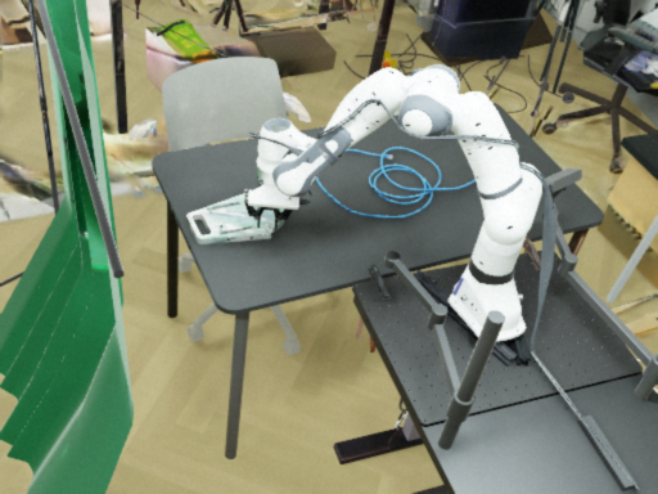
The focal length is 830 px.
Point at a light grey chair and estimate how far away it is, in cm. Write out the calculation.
Position in the image: (212, 90)
Edges: (225, 58), (240, 138)
Apparent size = √((240 - 225)² + (138 - 58)²) = 81 px
True size ≈ 29.4 cm
Distance from the camera = focal length · true size / apparent size = 830 · 29.4 / 81 = 301.3 cm
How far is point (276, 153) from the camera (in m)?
2.123
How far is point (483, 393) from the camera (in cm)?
205.0
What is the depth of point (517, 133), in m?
2.941
